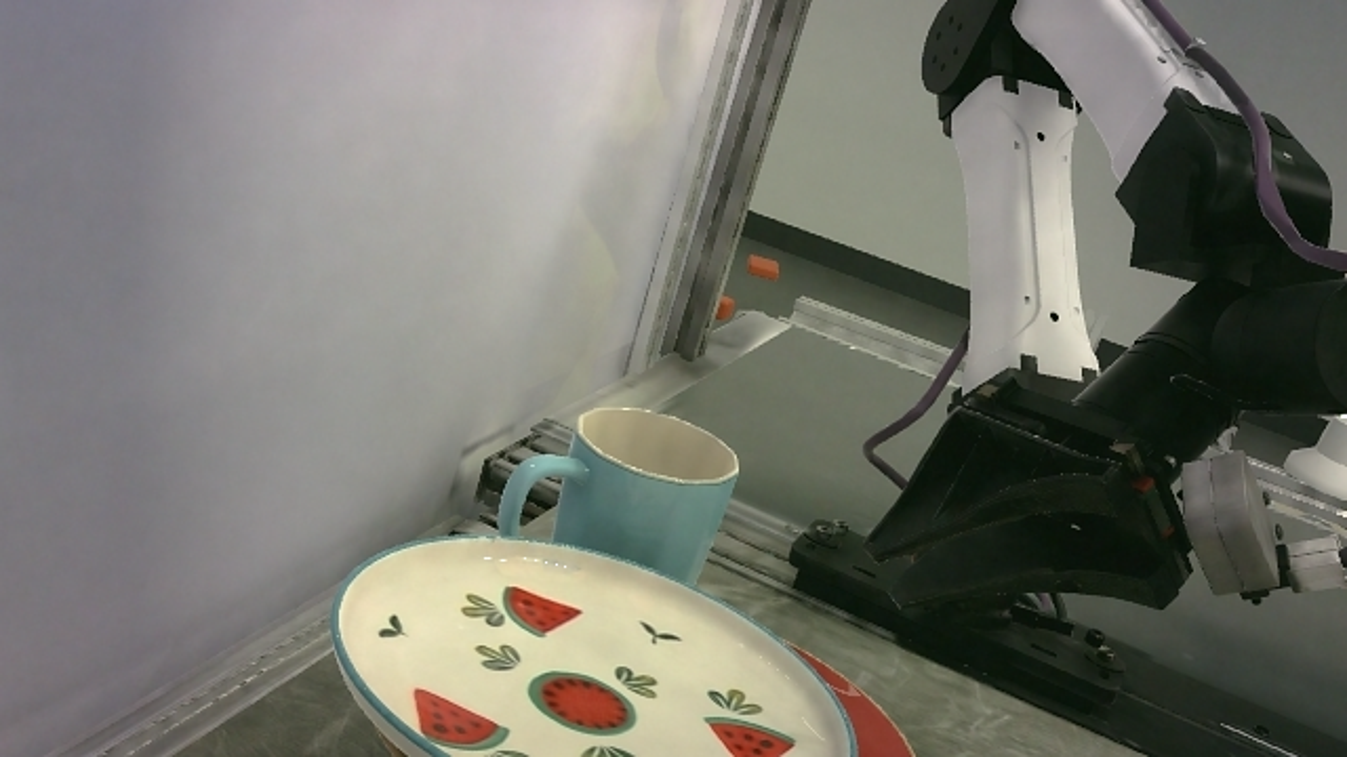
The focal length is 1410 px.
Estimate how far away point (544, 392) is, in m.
0.973
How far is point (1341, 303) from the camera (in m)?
0.565
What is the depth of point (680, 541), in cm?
67.3
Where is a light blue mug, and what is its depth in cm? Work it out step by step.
Pixel: (653, 512)
Endpoints: (526, 460), (723, 511)
Size in the image = √((723 − 526)² + (511 − 460)²) = 203 px
True size ≈ 10.1 cm
Depth = focal length × true size ÷ size in the image = 1410 × 10.1 ÷ 203 = 70.2 cm
